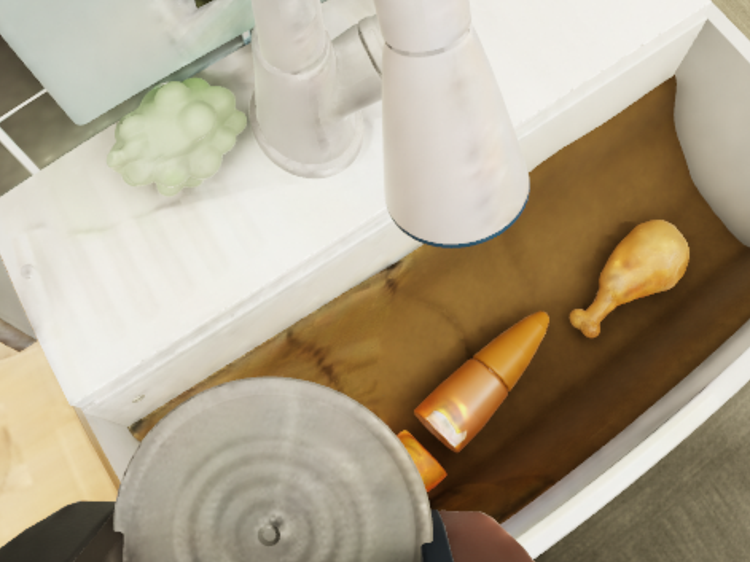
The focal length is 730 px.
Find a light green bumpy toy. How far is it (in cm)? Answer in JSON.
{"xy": [169, 117], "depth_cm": 28.7}
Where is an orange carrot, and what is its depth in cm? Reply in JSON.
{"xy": [453, 427], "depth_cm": 37.1}
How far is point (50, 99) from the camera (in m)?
0.294
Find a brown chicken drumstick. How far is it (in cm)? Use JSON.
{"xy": [650, 253], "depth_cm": 41.0}
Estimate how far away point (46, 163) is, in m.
0.327
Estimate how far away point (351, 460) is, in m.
0.092
